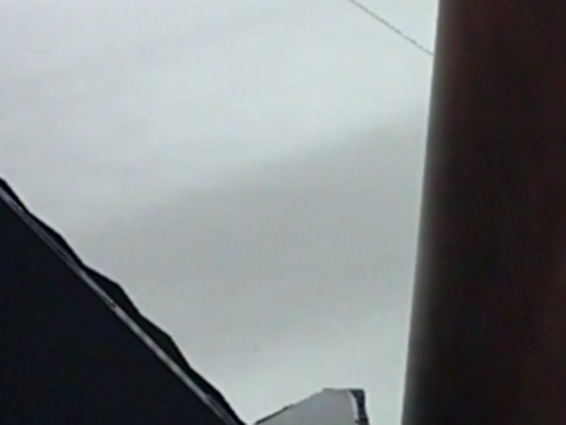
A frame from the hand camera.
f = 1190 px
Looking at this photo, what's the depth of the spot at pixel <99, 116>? Close to 0.370 m.
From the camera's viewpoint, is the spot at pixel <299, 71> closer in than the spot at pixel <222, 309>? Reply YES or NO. NO.
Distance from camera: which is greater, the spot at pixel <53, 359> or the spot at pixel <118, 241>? The spot at pixel <118, 241> sits farther back.
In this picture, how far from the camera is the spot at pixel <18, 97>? Looks like 0.380 m.
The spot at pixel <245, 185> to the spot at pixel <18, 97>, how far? About 0.089 m.
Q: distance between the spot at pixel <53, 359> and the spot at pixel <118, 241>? Around 0.301 m.
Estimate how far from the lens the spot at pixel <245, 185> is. The depth is 0.341 m.
